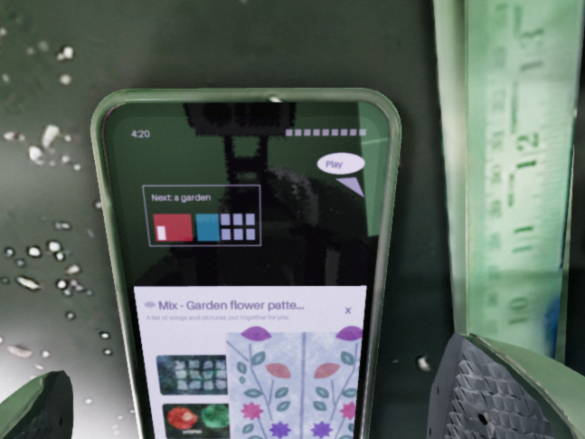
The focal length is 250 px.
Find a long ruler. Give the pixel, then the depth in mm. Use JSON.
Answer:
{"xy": [450, 80], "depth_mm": 72}

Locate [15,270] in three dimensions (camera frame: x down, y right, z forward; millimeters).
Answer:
(17, -91, 74)

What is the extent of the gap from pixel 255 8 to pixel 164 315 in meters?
0.09

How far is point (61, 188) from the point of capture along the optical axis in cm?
7.1

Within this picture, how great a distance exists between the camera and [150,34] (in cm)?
6.5

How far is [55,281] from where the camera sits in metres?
0.08

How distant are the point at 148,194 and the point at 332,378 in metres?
0.08

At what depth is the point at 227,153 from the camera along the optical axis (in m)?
0.06

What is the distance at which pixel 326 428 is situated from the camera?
0.279 ft

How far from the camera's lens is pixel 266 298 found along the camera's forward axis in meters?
0.07

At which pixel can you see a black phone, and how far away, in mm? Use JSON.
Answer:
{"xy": [247, 236], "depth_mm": 69}

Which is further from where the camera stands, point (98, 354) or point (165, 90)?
point (98, 354)

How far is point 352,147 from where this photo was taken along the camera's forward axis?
6.6 cm

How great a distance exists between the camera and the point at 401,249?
0.08m

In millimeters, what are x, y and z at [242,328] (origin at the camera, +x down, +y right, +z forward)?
(33, -16, 74)

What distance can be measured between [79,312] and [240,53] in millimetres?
97

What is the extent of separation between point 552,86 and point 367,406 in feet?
0.34
